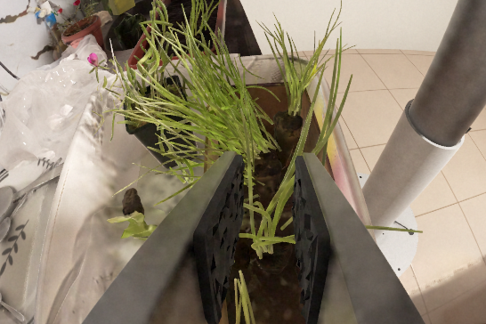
The lateral correction needed for the chive seedling located at 292,121 is to the right.
From the hand's current position, the steel spoon located at 0,234 is to the left.
Measured left/right from the fingertips, pixel 223,308 sits 0.040 m to the left.
Of the green chive seedling located at 273,256 and pixel 36,242, the one the claw is nearest to is the green chive seedling located at 273,256.
Looking down the gripper's axis, the fingertips are behind the chive seedling located at 292,121 by 0.153 m.
From the fingertips, the distance to pixel 39,309 comes to 0.209 m.
Seen from the camera, the steel spoon located at 0,234 lies at a depth of 0.235 m.
